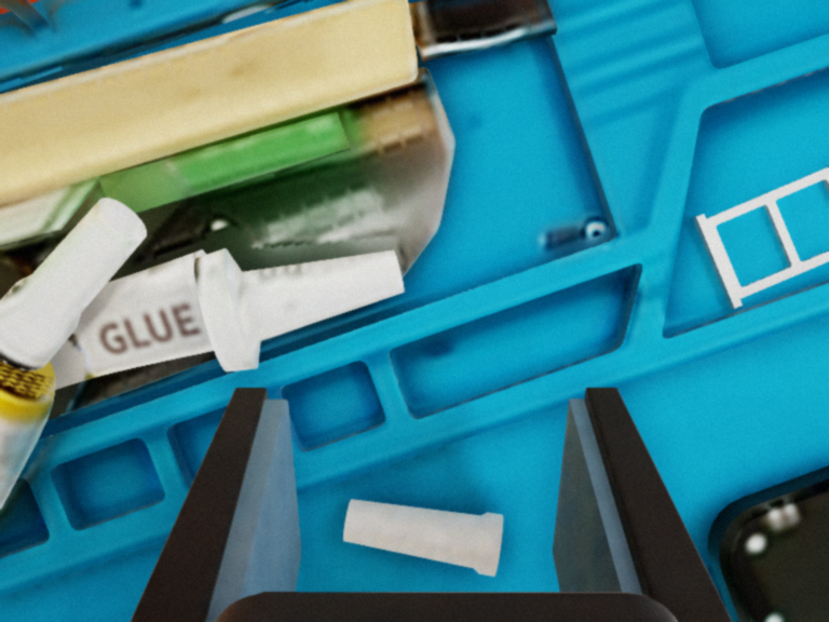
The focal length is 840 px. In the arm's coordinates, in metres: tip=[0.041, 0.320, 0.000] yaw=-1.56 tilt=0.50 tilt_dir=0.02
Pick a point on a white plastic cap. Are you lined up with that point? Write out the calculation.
White plastic cap: at (445, 539)
Going straight down, the gripper lands at: (424, 450)
Offset right in the image ≈ 0.003 m
Offset up in the image ≈ -0.012 m
Image right, in the arm's axes = (cos(yaw), sin(yaw)) = (cos(-1.56), sin(-1.56)) = (0.011, -1.000)
Image up, in the arm's axes = (-sin(yaw), cos(yaw)) = (1.000, 0.011)
Move = offset right · image right + offset up · image up = 0.003 · (0.011, -1.000) + (-0.012) · (1.000, 0.011) = (-0.012, -0.003) m
Goal = tip + move = (0.041, 0.320) + (-0.012, -0.003) = (0.029, 0.317) m
Distance to move = √((-0.012)² + (-0.003)²) = 0.012 m
Lined up (within 0.02 m)? 0.012 < 0.02, so yes
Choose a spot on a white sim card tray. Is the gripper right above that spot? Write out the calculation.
White sim card tray: at (735, 288)
Going straight down, the gripper lands at: (424, 450)
Offset right in the image ≈ 0.051 m
Offset up in the image ≈ 0.027 m
Image right, in the arm's axes = (cos(yaw), sin(yaw)) = (cos(-1.56), sin(-1.56)) = (0.011, -1.000)
Image up, in the arm's axes = (-sin(yaw), cos(yaw)) = (1.000, 0.011)
Move = offset right · image right + offset up · image up = 0.051 · (0.011, -1.000) + 0.027 · (1.000, 0.011) = (0.028, -0.051) m
Goal = tip + move = (0.041, 0.320) + (0.028, -0.051) = (0.069, 0.269) m
Distance to move = √(0.028² + (-0.051)²) = 0.058 m
Lined up (within 0.02 m)? 0.058 ≥ 0.02, so no
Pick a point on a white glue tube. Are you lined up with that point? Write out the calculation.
White glue tube: at (143, 312)
Going straight down, the gripper lands at: (424, 450)
Offset right in the image ≈ -0.042 m
Offset up in the image ≈ 0.024 m
Image right, in the arm's axes = (cos(yaw), sin(yaw)) = (cos(-1.56), sin(-1.56)) = (0.011, -1.000)
Image up, in the arm's axes = (-sin(yaw), cos(yaw)) = (1.000, 0.011)
Move = offset right · image right + offset up · image up = -0.042 · (0.011, -1.000) + 0.024 · (1.000, 0.011) = (0.024, 0.042) m
Goal = tip + move = (0.041, 0.320) + (0.024, 0.042) = (0.065, 0.362) m
Distance to move = √(0.024² + 0.042²) = 0.048 m
Lined up (within 0.02 m)? 0.048 ≥ 0.02, so no
